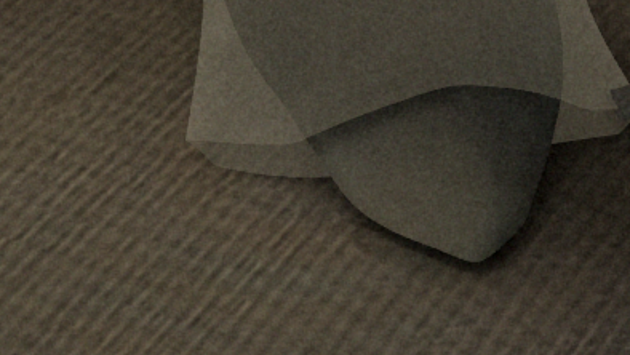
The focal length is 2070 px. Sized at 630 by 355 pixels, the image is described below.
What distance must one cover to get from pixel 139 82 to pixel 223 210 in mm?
97

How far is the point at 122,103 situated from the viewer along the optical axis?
88.8 cm

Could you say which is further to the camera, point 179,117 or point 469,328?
point 179,117

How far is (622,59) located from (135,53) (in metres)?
0.213

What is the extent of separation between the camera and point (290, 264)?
0.799 metres

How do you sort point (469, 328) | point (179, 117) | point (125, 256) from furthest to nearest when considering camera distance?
point (179, 117)
point (125, 256)
point (469, 328)

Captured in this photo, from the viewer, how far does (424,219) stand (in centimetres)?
79.2

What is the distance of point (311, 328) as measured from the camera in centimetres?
77.1

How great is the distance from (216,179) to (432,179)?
9.6cm

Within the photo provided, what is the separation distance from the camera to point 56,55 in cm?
92.0

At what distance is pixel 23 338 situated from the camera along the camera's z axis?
30.87 inches

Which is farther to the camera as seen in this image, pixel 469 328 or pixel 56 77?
pixel 56 77

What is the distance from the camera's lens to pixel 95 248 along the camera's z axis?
818 millimetres

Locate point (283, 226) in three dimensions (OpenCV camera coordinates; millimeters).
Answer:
(-12, 19, 816)

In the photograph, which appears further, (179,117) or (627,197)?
(179,117)

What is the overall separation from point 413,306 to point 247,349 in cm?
6.4

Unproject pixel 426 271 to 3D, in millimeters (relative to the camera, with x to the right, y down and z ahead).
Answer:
(42, 36, 788)

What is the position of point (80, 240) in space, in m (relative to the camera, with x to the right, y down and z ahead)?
(-0.093, 0.025, 0.823)

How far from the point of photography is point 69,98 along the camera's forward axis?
89.5cm

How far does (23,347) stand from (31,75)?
0.559ft

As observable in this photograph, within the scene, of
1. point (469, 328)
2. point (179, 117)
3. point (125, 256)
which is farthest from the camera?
point (179, 117)

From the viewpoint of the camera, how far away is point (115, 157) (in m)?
0.860

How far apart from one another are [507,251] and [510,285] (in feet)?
0.061
